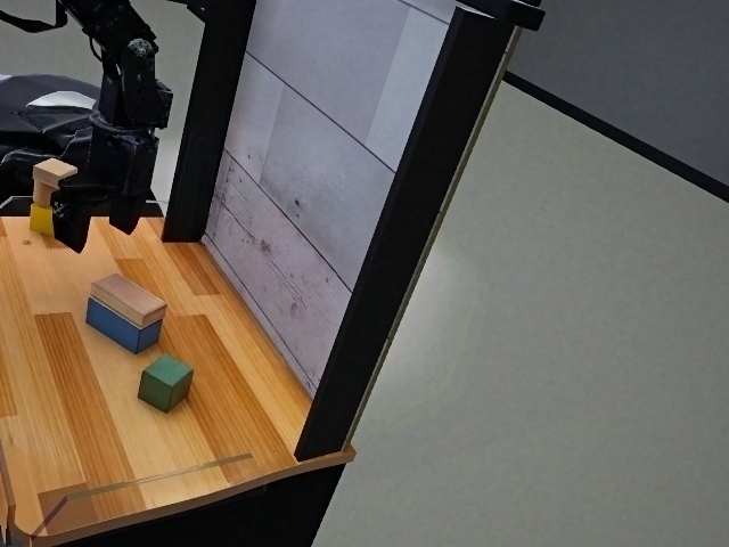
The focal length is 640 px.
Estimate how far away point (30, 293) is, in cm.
58.0
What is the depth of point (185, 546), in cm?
48.6
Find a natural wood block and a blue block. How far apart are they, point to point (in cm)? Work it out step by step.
Natural wood block: at (105, 290), depth ~ 54.6 cm
Blue block: at (95, 317), depth ~ 56.1 cm
Gap across the image ~ 2.9 cm
Depth gap = 56.1 - 54.6 = 1.5 cm
Total distance = sqrt(gap across the image**2 + depth gap**2) = sqrt(2.9**2 + 1.5**2) = 3.3 cm
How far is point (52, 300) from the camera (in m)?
0.582
